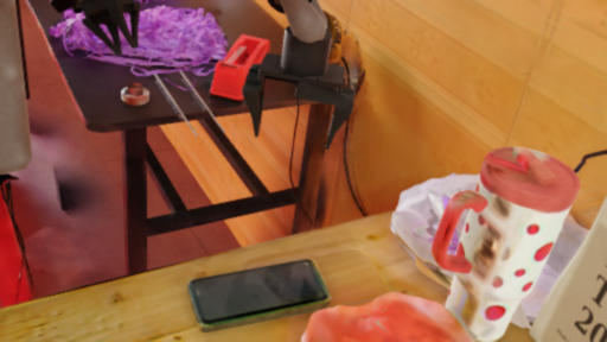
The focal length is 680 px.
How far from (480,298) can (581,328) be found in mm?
115

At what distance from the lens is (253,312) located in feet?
2.628

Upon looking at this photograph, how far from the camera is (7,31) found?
2.438 feet

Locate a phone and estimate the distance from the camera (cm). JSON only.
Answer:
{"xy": [221, 304], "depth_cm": 80.5}

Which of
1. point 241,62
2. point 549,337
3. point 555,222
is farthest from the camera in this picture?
point 241,62

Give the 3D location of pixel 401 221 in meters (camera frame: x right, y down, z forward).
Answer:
(0.132, 0.068, 0.914)

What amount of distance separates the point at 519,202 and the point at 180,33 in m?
0.838

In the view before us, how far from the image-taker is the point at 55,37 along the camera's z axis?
133.0cm

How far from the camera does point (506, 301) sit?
2.527 feet

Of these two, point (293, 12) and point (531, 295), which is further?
point (531, 295)

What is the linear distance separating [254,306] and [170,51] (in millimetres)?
669

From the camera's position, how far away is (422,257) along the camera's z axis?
883 millimetres

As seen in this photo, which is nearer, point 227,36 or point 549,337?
point 549,337

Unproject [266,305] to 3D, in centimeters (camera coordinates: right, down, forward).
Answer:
(-4.5, 16.1, 81.2)

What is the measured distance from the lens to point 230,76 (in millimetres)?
1180

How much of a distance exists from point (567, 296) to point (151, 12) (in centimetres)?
93.3

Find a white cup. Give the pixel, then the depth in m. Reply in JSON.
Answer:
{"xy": [493, 229], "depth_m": 0.725}

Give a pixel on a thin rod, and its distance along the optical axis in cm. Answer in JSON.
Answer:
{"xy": [176, 106], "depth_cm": 116.0}

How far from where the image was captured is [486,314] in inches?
31.14

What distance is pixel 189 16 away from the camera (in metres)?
1.429
